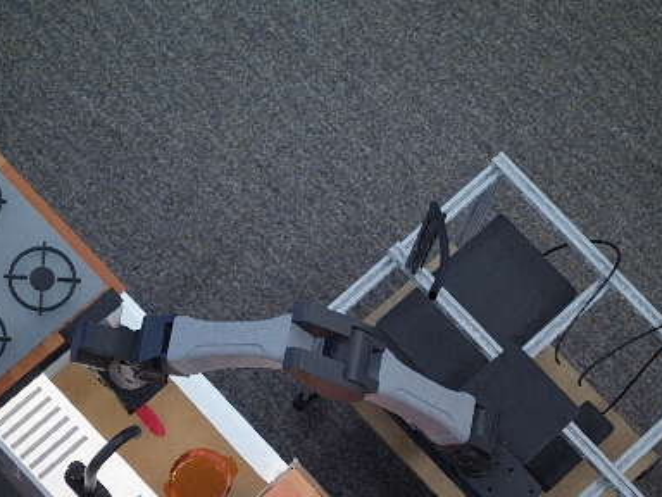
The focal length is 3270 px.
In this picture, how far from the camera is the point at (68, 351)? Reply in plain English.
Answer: 4.39 m.
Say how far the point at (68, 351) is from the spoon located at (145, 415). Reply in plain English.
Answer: About 0.14 m, straight-line.
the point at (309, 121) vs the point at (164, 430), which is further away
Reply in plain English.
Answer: Looks like the point at (309, 121).
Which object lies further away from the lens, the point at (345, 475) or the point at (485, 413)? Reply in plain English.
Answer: The point at (345, 475) is the farther one.
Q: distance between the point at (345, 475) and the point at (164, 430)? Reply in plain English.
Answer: Just about 0.57 m.
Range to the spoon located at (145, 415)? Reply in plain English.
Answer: It's 4.40 m away.
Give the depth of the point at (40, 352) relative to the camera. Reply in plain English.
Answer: 4.37 m.
